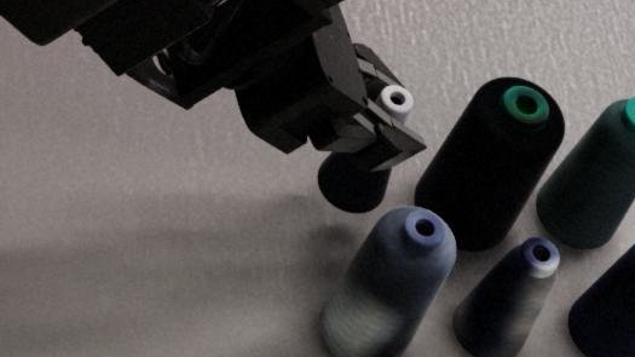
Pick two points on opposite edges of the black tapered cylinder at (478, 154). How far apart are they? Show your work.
Actual size ~ 6.0 cm
Opposite edges: (448, 135), (533, 190)
Size in the image = sqrt((533 - 448)**2 + (190 - 135)**2) = 101 px
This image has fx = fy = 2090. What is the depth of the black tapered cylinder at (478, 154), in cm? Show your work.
Distance from the camera = focal length * actual size / size in the image = 2090 * 6.0 / 101 = 124.2 cm
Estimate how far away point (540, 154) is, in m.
1.21
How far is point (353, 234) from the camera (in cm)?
126.8
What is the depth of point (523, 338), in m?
1.23
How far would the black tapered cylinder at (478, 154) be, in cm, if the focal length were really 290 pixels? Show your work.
Distance from the camera = focal length * actual size / size in the image = 290 * 6.0 / 101 = 17.2 cm
